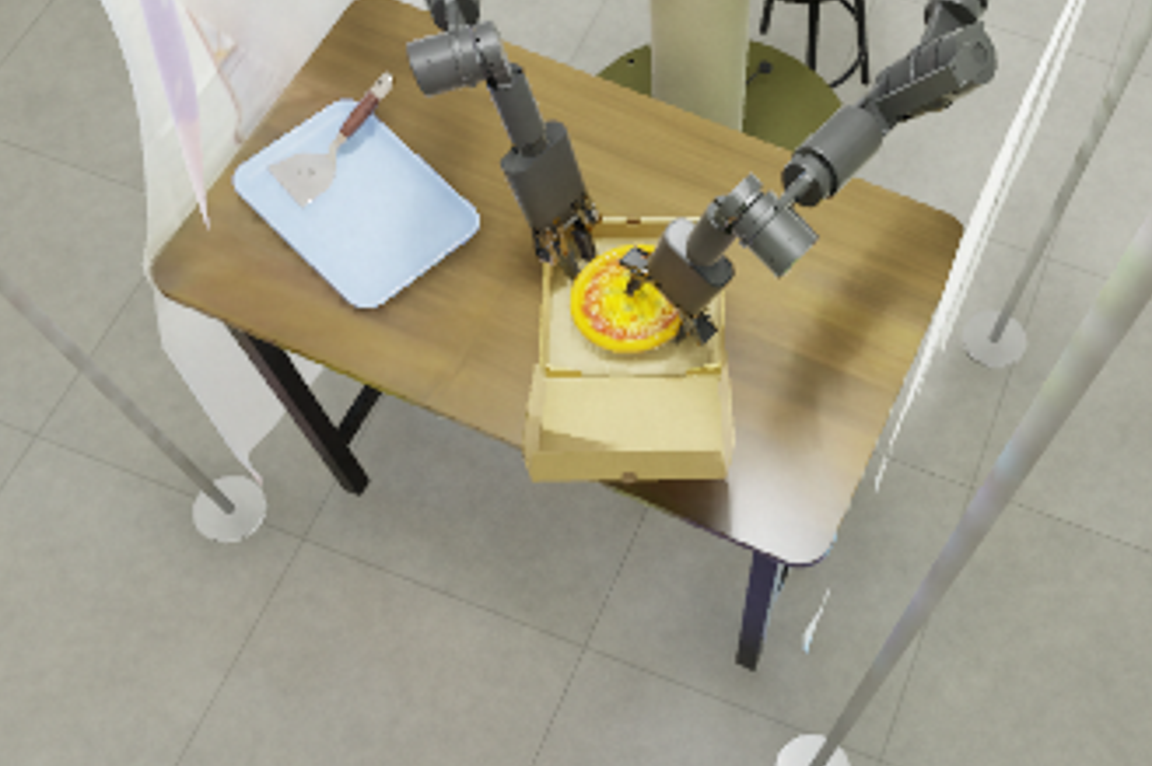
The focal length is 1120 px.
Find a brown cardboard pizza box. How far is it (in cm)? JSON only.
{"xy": [663, 414], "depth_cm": 141.6}
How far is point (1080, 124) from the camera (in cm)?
264.4
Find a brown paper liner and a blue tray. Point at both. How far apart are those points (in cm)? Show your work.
Brown paper liner: pixel (593, 362), depth: about 152.4 cm
Blue tray: pixel (383, 183), depth: about 161.9 cm
Gap in the image plane: about 41.7 cm
Depth gap = 161.9 - 152.4 = 9.5 cm
Straight-line distance = sqrt(gap in the image plane^2 + depth gap^2) = sqrt(41.7^2 + 9.5^2) = 42.8 cm
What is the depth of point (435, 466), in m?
2.272
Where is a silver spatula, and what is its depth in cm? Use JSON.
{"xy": [292, 169], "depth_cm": 161.7}
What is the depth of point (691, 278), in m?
1.354
